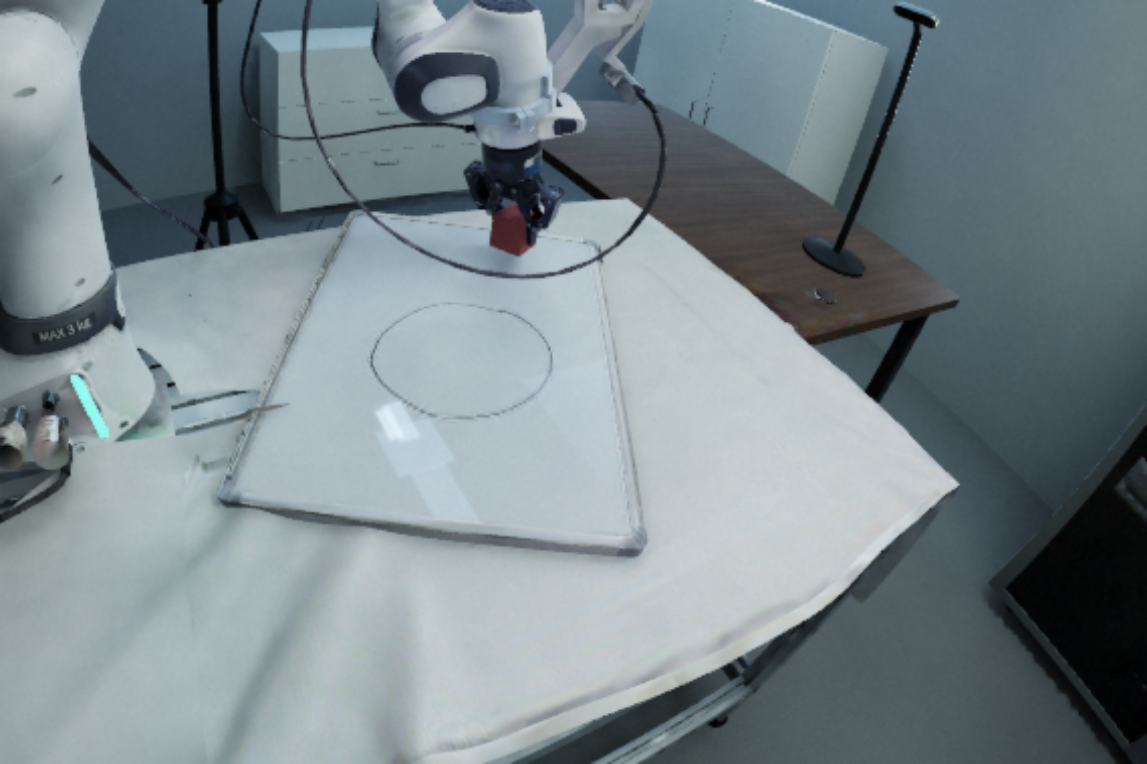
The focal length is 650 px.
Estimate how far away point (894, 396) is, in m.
2.187
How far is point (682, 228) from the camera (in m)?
1.207
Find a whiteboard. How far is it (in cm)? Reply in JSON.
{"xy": [430, 448], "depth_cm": 63.0}
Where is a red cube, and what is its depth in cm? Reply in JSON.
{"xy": [504, 222], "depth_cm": 86.0}
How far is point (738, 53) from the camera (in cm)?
219.8
